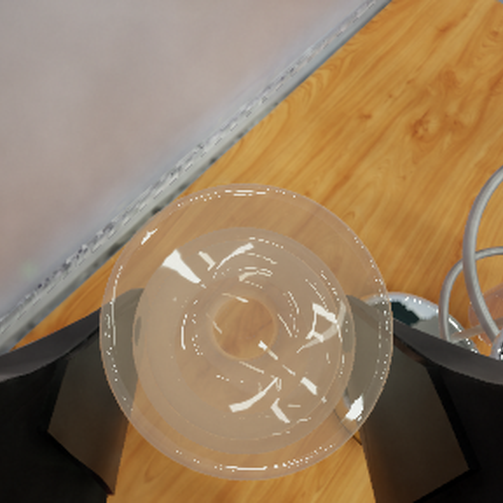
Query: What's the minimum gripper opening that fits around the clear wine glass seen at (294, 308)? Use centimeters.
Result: 5.5
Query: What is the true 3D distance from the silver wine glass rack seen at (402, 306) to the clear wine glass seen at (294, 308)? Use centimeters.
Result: 32.4
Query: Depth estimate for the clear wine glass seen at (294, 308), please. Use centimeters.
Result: 7.8
